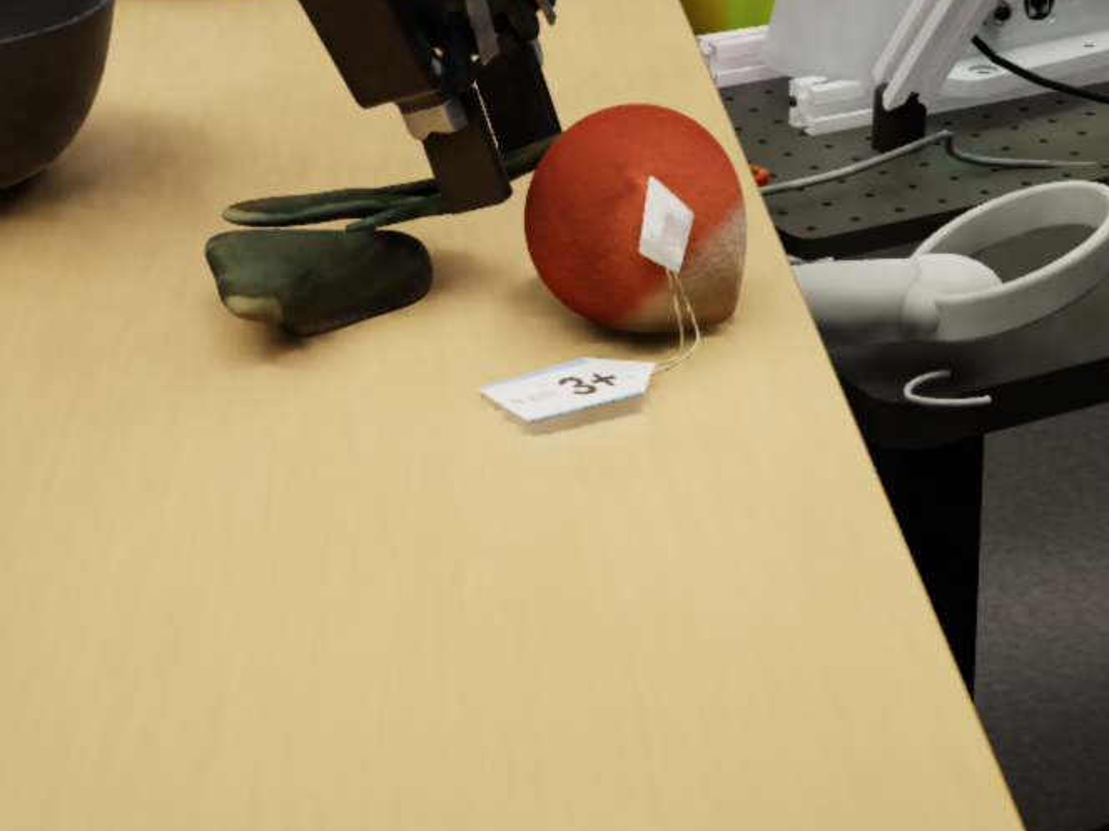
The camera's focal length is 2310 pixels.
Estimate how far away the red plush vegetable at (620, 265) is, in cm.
74.1
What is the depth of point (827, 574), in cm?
58.4
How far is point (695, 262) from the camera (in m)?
0.71
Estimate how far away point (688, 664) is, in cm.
54.2
